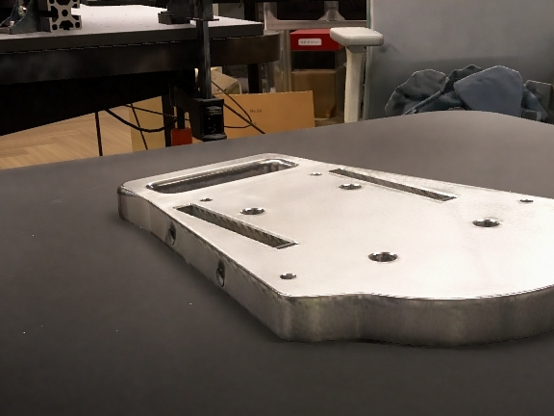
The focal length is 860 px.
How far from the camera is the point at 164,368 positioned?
33.1cm

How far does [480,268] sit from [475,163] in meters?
0.274

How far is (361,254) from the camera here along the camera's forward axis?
38.5 centimetres

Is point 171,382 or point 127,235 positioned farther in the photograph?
point 127,235

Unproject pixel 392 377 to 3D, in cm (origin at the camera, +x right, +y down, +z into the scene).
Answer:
(4.3, 6.2, 31.5)

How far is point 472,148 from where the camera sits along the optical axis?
0.669 metres

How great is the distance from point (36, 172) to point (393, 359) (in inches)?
15.95

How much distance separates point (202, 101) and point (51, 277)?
349 millimetres

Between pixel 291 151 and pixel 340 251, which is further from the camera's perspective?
pixel 291 151

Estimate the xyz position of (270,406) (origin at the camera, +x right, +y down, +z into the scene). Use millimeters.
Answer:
(-2, 69, 299)

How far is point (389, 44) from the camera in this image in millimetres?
2105

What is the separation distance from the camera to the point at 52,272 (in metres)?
0.441

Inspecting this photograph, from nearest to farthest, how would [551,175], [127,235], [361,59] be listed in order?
[127,235] < [551,175] < [361,59]

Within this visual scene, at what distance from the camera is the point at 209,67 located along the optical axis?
29.84 inches

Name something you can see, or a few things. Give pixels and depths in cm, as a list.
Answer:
- silver metal plate [273, 234]: 42.0 cm

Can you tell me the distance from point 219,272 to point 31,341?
0.296 ft

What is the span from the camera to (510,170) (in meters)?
0.598

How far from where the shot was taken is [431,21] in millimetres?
2147
